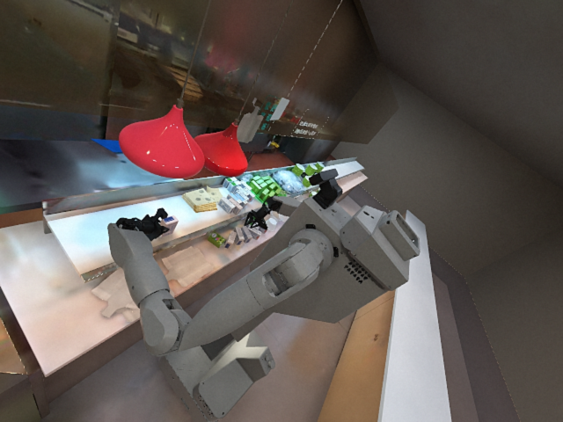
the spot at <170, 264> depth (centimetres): 111
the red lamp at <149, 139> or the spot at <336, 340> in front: red lamp at <149, 139>
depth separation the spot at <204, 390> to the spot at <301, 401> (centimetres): 56
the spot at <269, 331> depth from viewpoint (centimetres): 199
